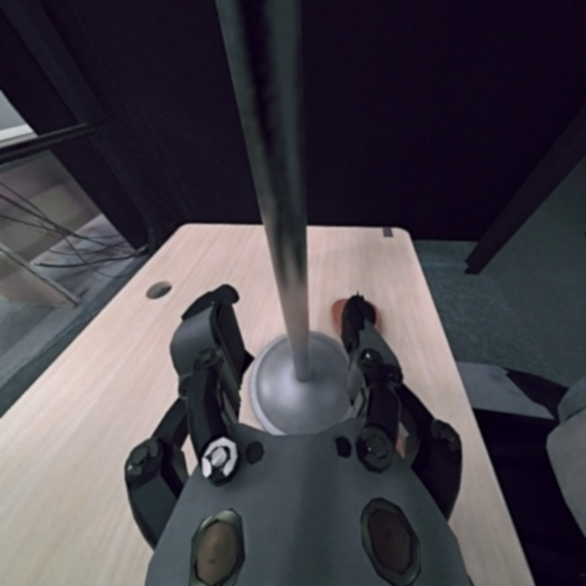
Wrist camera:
- Say which is nearer to the lens: the spot at 99,500 or the spot at 483,543.
(A) the spot at 99,500
(B) the spot at 483,543
- (B)
- Relative to the camera, is the spot at 470,373 nearer than the spot at 568,553?
(A) No
(B) Yes
- (A)
- Depth of the spot at 450,451 from the viewer?
(A) 3.9cm
(B) 10.6cm
(C) 6.4cm
(D) 17.4cm
- (C)
- Work out which of the spot at 471,491 and the spot at 305,569 is closer to the camera.
(A) the spot at 305,569
(B) the spot at 471,491
- (A)
- Using depth, how far is the spot at 568,553 from the spot at 471,491?
(A) 39.7cm
(B) 102.8cm
(C) 63.9cm
(D) 165.4cm
- (A)
